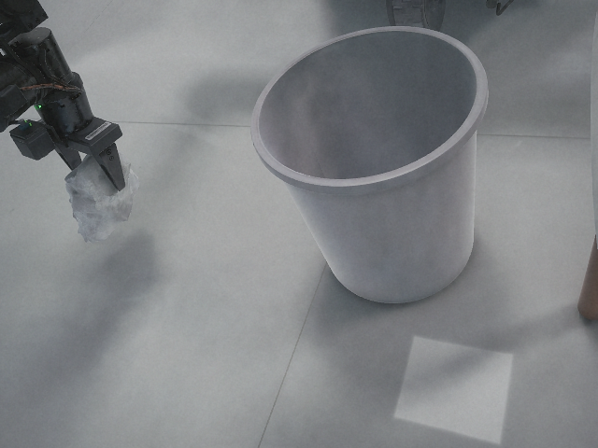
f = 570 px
Seen from the camera, the spot at pixel (x=261, y=262) lies further off than the spot at pixel (x=511, y=259) by about 101 mm.
Relative to the camera, the grey trash bin at pixel (x=322, y=133) sits at a depth of 684 mm.
The camera sees the spot at pixel (x=565, y=139) at a depth of 751 mm.
The spot at pixel (x=201, y=88) is at a depth of 1065 mm.
The distance between the lens and the spot at pixel (x=436, y=176) is 505 mm.
The range from the camera to the spot at pixel (x=136, y=142) is 1015 mm.
The spot at pixel (x=438, y=288) is at a depth of 656 mm.
